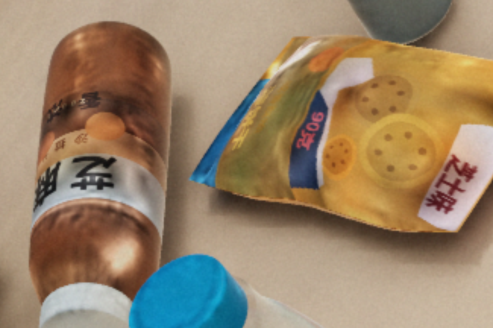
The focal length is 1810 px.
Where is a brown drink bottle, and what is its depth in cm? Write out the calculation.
Pixel: (122, 190)
Edge pixels: (38, 159), (166, 169)
Size in the image = √((166 - 38)² + (169 - 159)²) = 128 px
True size ≈ 5.9 cm
Depth = focal length × true size / size in the image = 1810 × 5.9 / 128 = 83.4 cm
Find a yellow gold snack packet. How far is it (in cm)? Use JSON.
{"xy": [427, 167], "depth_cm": 72.5}
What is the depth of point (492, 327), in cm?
68.5
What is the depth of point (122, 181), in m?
0.800
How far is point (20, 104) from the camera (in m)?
0.979
